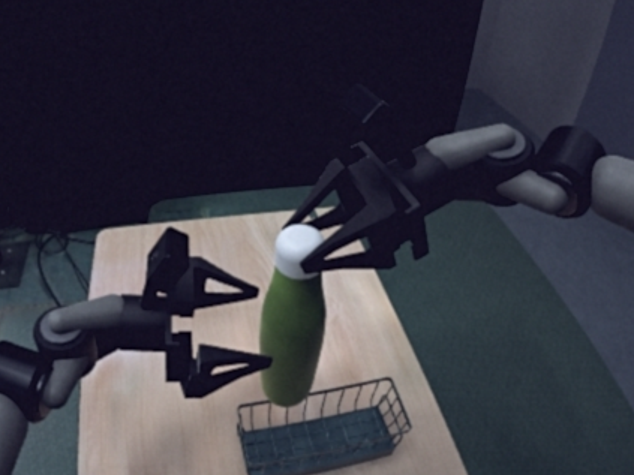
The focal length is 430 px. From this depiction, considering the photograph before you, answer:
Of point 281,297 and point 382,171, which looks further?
point 281,297

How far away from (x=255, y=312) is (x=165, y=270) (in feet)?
1.598

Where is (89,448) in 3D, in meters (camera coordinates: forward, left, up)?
(0.547, 0.348, -0.329)

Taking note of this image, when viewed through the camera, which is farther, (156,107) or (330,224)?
(156,107)

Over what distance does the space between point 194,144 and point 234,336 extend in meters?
1.443

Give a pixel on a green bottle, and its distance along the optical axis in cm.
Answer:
(293, 351), 41.9 cm

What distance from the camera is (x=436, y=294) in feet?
6.034

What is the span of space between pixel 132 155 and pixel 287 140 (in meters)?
0.769

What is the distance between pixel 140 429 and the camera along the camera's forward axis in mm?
591

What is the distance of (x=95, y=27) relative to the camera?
1331 millimetres

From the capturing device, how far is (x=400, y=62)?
1.987 m

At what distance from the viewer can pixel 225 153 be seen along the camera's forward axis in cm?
205.8

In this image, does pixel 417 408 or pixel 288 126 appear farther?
pixel 288 126

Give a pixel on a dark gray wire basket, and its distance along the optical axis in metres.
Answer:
[360, 426], 0.633 metres

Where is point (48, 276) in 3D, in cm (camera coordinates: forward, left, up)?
(163.2, 117.3, -16.7)

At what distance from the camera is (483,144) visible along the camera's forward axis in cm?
33.1

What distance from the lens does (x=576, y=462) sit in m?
1.265

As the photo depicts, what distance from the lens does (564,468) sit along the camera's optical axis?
4.093 feet

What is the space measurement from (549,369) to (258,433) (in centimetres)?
147.2
